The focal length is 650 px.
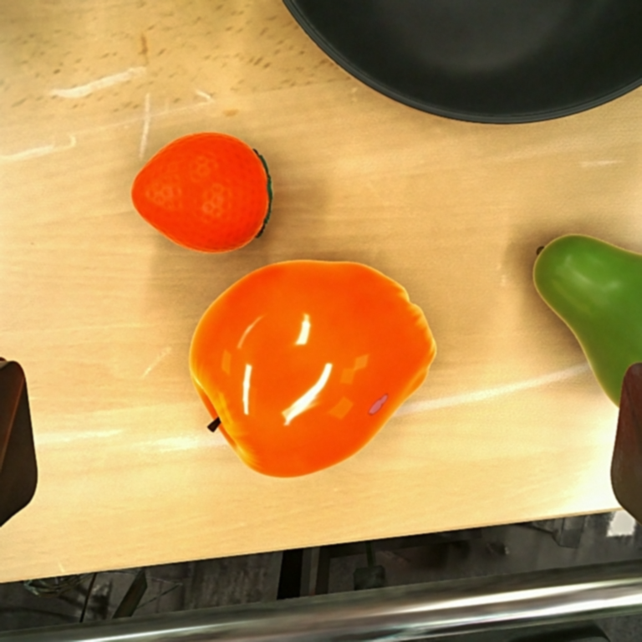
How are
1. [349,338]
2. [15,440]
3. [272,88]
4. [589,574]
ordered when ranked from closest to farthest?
[15,440], [349,338], [272,88], [589,574]

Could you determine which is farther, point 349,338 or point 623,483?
point 349,338

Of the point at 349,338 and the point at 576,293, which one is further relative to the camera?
the point at 576,293

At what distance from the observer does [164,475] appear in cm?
29.0

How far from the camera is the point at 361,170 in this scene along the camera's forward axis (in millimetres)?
275

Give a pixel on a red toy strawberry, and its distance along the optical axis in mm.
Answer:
(196, 190), 229 mm

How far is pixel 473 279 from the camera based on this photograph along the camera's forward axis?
0.279m

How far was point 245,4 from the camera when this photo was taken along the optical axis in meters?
0.269

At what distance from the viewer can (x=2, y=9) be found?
27.1cm

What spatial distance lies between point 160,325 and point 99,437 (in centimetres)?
5.8

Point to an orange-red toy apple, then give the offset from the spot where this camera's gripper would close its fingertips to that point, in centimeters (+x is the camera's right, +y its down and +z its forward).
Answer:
(354, 328), offset (1.0, -0.8, 10.6)

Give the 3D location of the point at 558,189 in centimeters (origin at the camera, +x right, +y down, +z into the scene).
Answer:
(10.0, -5.6, 27.4)

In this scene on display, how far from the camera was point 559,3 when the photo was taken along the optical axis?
0.263m

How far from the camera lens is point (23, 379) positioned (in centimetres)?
9.2

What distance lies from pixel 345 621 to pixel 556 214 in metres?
0.215

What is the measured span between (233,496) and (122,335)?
0.284 ft

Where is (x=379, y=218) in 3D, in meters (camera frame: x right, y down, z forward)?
(0.025, -0.044, 0.277)

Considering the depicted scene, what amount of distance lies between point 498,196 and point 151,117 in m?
0.150

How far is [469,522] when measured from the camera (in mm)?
290
